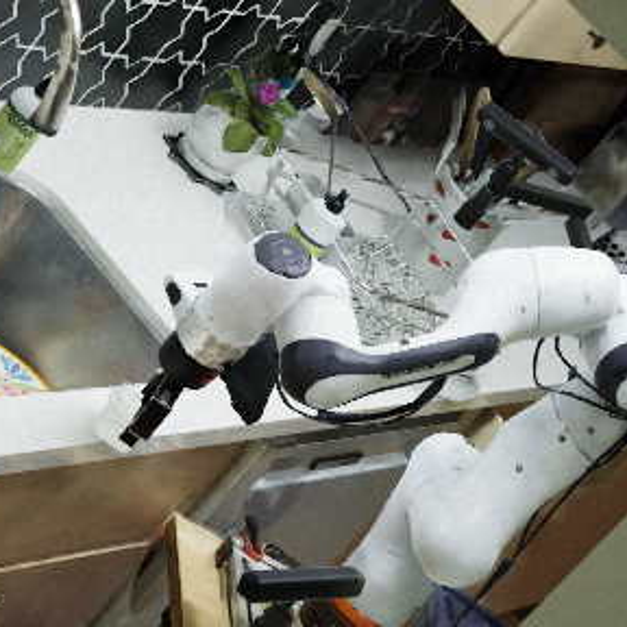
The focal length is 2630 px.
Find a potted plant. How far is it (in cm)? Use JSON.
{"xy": [214, 136], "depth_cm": 404.4}
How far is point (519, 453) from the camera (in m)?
3.257
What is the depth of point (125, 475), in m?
3.460
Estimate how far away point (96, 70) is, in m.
3.951
